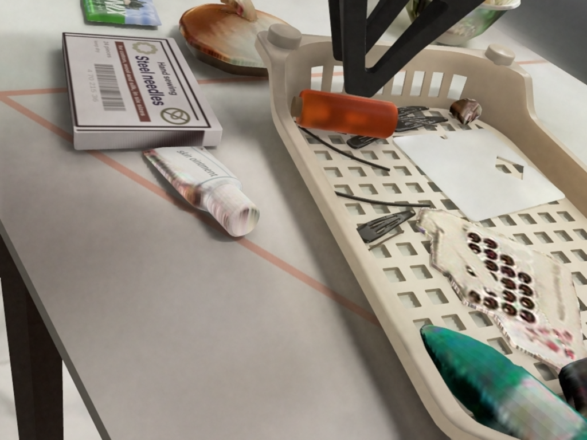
Tell me how far into the scene the small brown hair clip located at (468, 112) sits, measured from the camera.
(1) 362 mm
(2) 232 mm
(3) 566 mm
(4) 148 mm
Answer: 1
Along the viewing direction, how far away is the small white ointment tube located at (187, 178)?
(1) 412 mm
(2) 252 mm
Answer: 2
between pixel (226, 224) and the white printed box located at (119, 108) which is further from camera
(1) pixel (226, 224)
(2) the white printed box located at (119, 108)
Answer: 2
Guess how far pixel (501, 362) is from the lens.
(1) 198 mm
(2) 422 mm
Answer: 1
